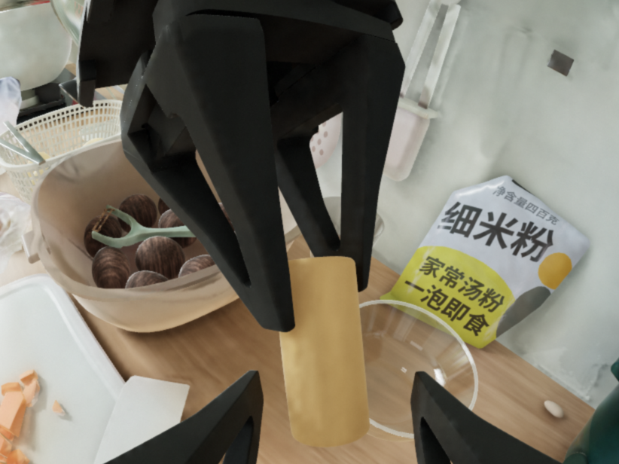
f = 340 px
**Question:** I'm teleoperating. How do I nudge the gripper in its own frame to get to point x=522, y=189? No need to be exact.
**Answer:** The move is 17 centimeters right, 3 centimeters up and 20 centimeters forward.

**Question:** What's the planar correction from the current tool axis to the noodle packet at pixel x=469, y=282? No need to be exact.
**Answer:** In the gripper's own frame, pointing the fingers straight at the noodle packet at pixel x=469, y=282 calls for a shift of 13 centimeters right and 7 centimeters down.

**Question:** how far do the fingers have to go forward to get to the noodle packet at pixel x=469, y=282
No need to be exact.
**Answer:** About 21 centimeters.

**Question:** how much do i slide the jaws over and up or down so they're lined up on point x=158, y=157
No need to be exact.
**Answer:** Adjust 5 centimeters left and 7 centimeters up.

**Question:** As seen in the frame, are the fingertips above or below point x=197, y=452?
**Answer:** The fingertips appear above point x=197, y=452 in the frame.

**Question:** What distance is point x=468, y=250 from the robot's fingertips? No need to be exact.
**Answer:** It's 25 centimeters.

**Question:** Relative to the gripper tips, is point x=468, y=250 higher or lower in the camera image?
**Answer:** Point x=468, y=250 is higher in the camera image.

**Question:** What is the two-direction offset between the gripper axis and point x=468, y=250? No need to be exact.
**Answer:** In the end effector's frame, pointing the fingers straight at point x=468, y=250 calls for a shift of 12 centimeters right and 4 centimeters down.

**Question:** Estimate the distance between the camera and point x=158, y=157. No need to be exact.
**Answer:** It's 9 centimeters away.

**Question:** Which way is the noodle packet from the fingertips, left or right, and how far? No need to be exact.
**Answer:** Approximately 13 centimeters right.

